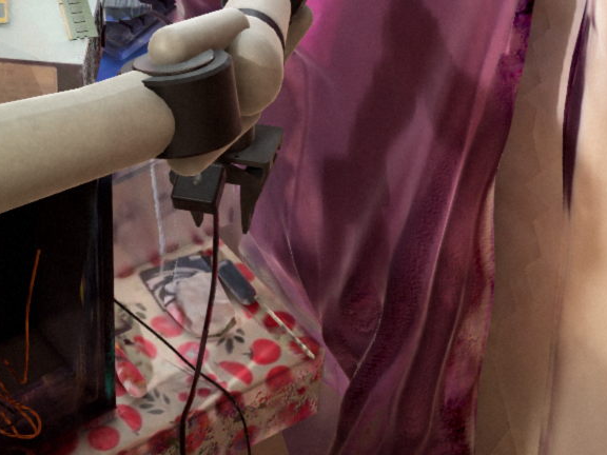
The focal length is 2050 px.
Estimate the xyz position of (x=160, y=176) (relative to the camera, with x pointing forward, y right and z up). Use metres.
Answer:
(2.280, -0.159, 0.057)

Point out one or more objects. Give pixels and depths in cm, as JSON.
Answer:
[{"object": "black power cord", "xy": [215, 276], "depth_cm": 212.8}, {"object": "green ram stick", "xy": [83, 18], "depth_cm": 189.4}]

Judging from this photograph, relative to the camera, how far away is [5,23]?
74.27 inches

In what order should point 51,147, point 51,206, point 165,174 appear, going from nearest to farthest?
point 51,147 < point 51,206 < point 165,174

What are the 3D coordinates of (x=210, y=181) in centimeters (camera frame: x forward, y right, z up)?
(183.4, -8.3, 4.1)

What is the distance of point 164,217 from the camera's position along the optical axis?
91.47 inches

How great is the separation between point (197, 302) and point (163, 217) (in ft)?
0.38

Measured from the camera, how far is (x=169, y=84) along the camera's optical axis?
1.52 m

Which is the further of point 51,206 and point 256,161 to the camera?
point 51,206

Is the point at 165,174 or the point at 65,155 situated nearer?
the point at 65,155

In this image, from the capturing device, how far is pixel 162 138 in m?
1.53

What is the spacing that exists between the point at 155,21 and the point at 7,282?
1.187 feet

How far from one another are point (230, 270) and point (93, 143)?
83.8 centimetres

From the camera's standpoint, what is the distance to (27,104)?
4.886 ft

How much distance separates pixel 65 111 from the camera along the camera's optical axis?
1489 millimetres

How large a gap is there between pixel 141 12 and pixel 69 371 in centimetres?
45.0

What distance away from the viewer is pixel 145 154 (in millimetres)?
1526

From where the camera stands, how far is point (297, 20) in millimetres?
1813
